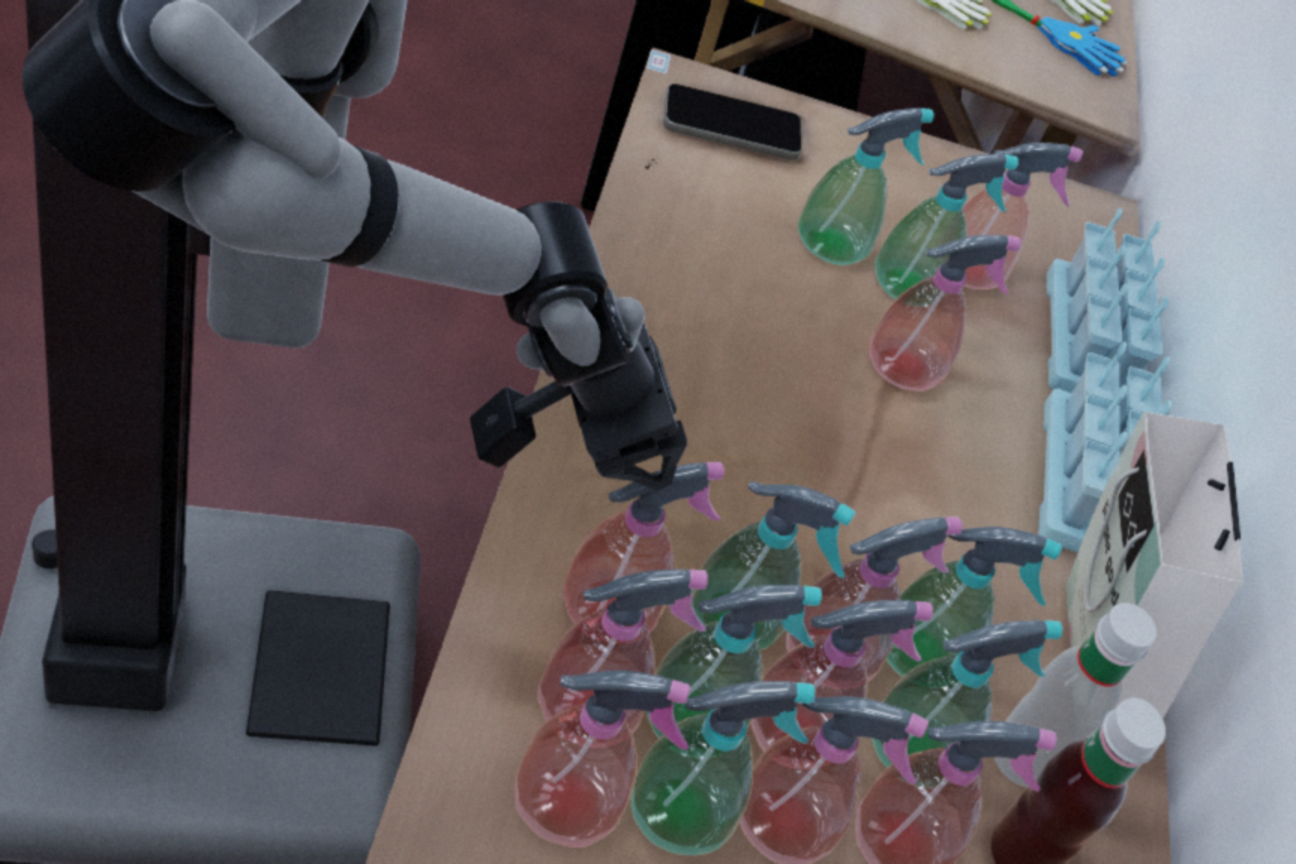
Q: From the camera, how far is the dark red sauce bottle at pixel (1086,767)? Give it in feet. Roughly is fine. Use a full sentence.
A: The dark red sauce bottle at pixel (1086,767) sits 4 ft from the camera.
Q: depth of the green spray bottle at pixel (830,225)
Give it in feet. Roughly is fine. Use a full sentence.
A: Measured from the camera, the green spray bottle at pixel (830,225) is 5 ft away.
Q: Verify: width of the green spray bottle at pixel (830,225) > 0.4 ft? Write 1 for yes and 0 for no.
A: 0
Q: Let me check the distance from the black smartphone at pixel (683,108) to the dark red sauce bottle at pixel (1086,767). Give it in feet. Roughly is fine. Use a full sentence.
A: Measured point to point, the black smartphone at pixel (683,108) and the dark red sauce bottle at pixel (1086,767) are 3 ft apart.
Q: What's the distance to the black smartphone from the camera position? Give it in feet. Roughly is fine. Use a full sentence.
A: From the viewpoint of this photo, the black smartphone is 6 ft away.
